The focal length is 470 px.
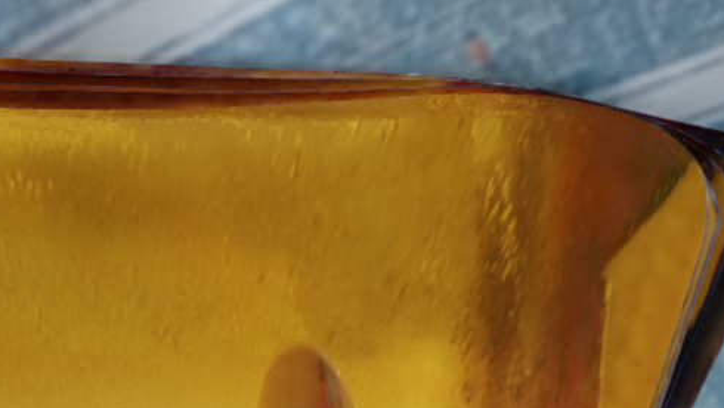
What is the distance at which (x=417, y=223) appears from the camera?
13.3 cm

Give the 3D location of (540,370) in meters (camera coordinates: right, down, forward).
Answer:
(0.051, 0.048, 0.142)

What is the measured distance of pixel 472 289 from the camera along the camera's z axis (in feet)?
0.47

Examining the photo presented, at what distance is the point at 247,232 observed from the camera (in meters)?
0.13

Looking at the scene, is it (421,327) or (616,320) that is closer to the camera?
(616,320)

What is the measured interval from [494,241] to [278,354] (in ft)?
0.22

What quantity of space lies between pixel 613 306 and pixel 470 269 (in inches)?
1.44

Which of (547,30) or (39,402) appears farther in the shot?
(39,402)

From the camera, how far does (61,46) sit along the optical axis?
114 millimetres

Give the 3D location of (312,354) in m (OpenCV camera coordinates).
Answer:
(-0.011, 0.033, 0.105)

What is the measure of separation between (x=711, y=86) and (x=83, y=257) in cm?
18.1

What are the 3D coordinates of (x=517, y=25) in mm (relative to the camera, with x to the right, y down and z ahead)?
(39, -45, 117)

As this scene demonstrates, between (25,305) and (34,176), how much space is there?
4.6 cm

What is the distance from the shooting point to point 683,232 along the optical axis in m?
0.10

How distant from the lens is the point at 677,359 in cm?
10.3

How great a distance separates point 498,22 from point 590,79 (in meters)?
0.03

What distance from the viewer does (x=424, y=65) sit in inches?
4.75

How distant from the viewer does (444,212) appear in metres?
0.13

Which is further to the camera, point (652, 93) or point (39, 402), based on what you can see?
point (39, 402)

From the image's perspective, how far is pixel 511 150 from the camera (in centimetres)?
12.2

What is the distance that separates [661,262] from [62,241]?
15.3 cm
